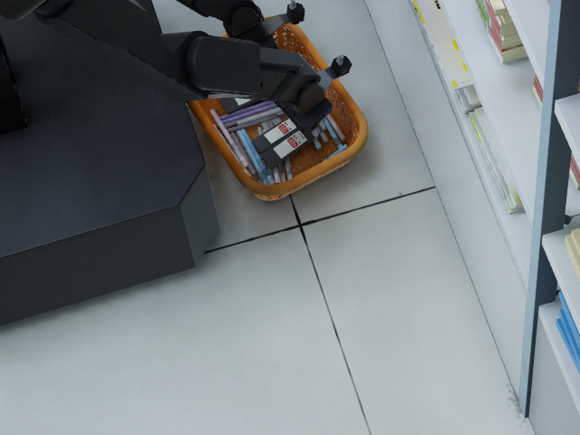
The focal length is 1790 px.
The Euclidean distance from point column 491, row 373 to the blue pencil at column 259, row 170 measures 2 feet.
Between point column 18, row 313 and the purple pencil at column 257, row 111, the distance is 2 feet.
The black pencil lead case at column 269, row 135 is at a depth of 11 feet.
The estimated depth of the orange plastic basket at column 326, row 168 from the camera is 10 feet.
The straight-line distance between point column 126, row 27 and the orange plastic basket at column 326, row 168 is 2 feet.
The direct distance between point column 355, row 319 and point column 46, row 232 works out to 2 feet.
